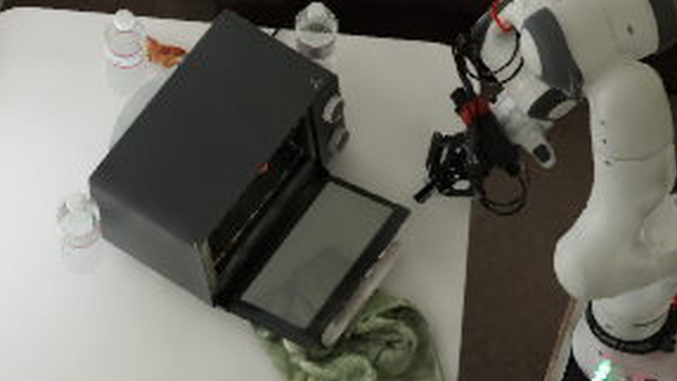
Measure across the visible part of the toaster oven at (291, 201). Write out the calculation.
Physical size ≈ 46.7 cm
Endpoints: (128, 99), (392, 264)
Size in pixels = √((392 − 128)² + (264 − 99)²) = 311 px
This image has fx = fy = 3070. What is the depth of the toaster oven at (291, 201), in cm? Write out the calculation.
Depth = focal length × physical size ÷ size in pixels = 3070 × 46.7 ÷ 311 = 461.0 cm
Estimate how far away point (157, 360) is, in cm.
456.5
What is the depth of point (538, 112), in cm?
447.4
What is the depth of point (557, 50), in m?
4.058
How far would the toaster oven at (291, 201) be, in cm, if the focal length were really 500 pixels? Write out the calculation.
Depth = focal length × physical size ÷ size in pixels = 500 × 46.7 ÷ 311 = 75.1 cm
